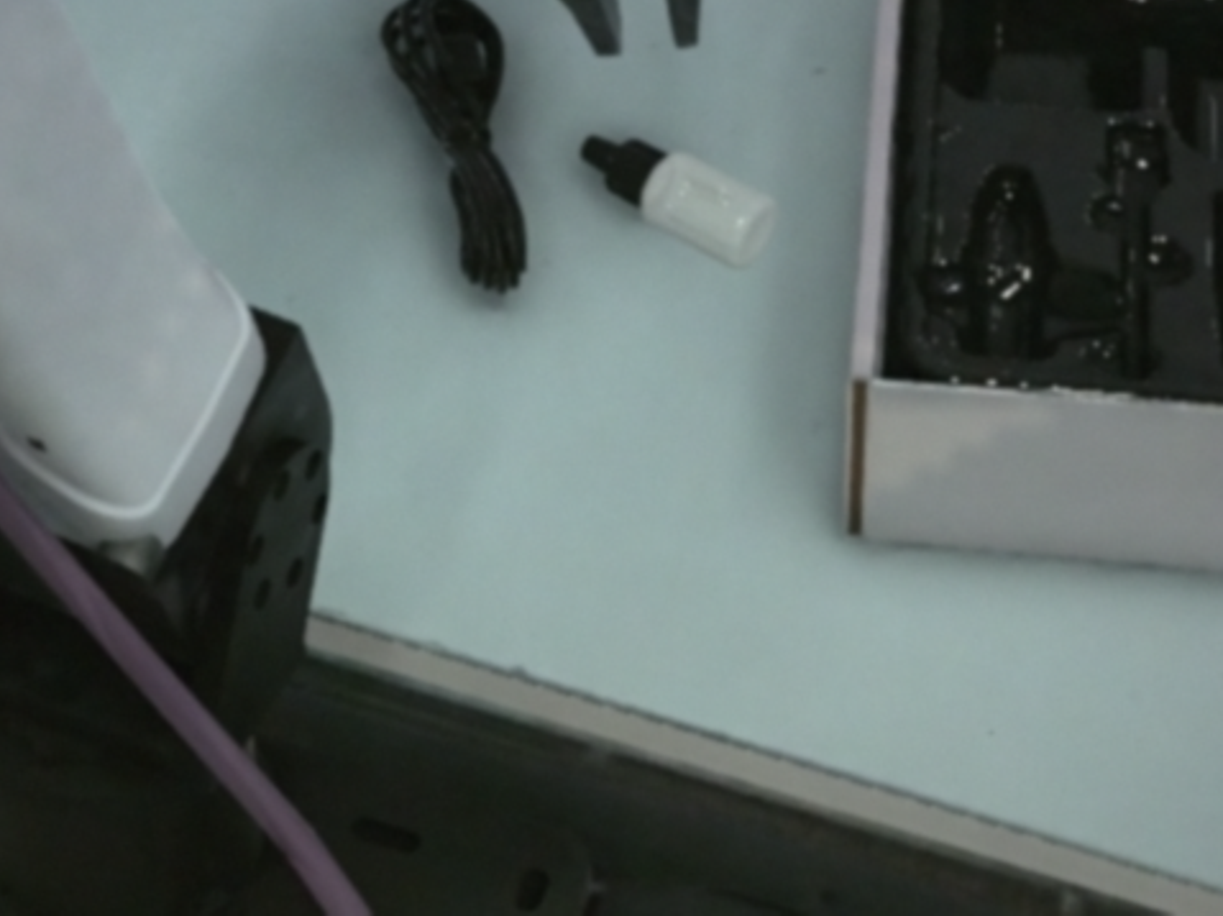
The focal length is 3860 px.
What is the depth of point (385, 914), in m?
0.834
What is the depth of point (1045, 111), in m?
0.955
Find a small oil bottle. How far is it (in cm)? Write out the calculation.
Location: (694, 211)
Edges: (650, 179), (769, 243)
Span in the image = √((769 − 650)² + (243 − 179)²) = 135 px
True span ≈ 3.5 cm
Depth = focal length × true span / span in the image = 3860 × 3.5 / 135 = 100.1 cm
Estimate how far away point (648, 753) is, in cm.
91.2
